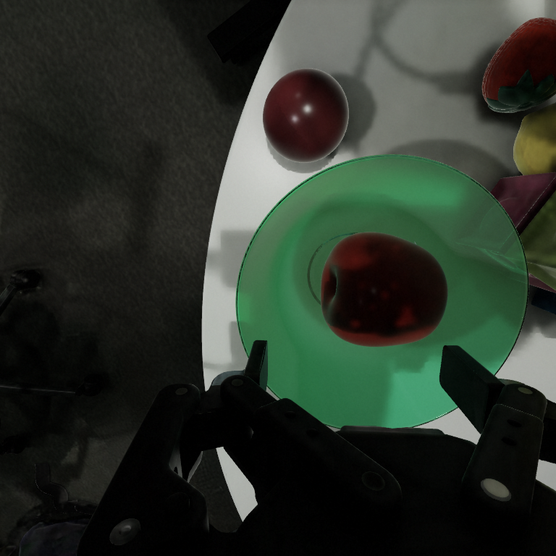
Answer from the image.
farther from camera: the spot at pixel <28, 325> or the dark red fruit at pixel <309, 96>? spot at pixel <28, 325>
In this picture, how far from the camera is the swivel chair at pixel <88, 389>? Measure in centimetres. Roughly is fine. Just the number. 105
